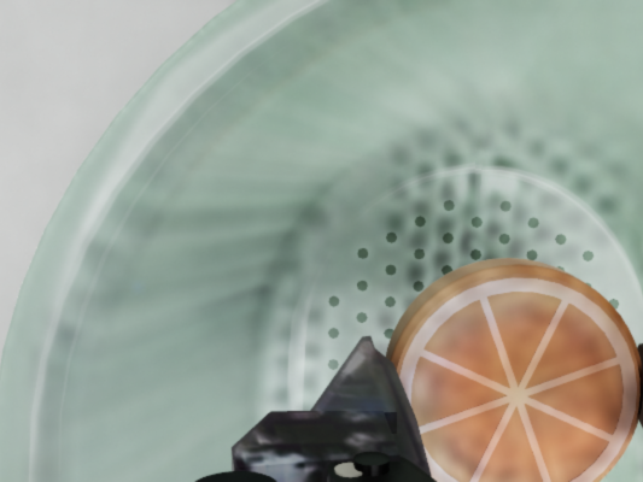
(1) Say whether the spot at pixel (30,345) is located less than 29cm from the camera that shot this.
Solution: yes
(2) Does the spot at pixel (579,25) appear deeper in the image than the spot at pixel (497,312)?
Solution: no
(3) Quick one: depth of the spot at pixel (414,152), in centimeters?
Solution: 22.0cm
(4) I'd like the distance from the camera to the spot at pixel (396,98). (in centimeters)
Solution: 17.7cm
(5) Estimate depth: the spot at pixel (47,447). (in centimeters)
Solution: 13.7cm
